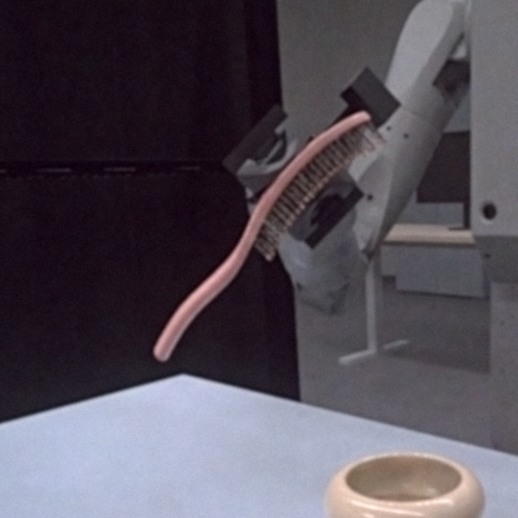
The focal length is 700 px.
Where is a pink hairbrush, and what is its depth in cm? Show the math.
Position in the image: (204, 293)
Endpoints: (168, 324), (368, 121)
Size in the image = sqrt((368 - 168)**2 + (324 - 121)**2) = 285 px
Actual size ~ 19.7 cm
Distance = focal length * actual size / size in the image = 700 * 19.7 / 285 = 48.4 cm
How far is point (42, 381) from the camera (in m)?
1.75
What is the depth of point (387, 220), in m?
1.13
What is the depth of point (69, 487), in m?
0.70
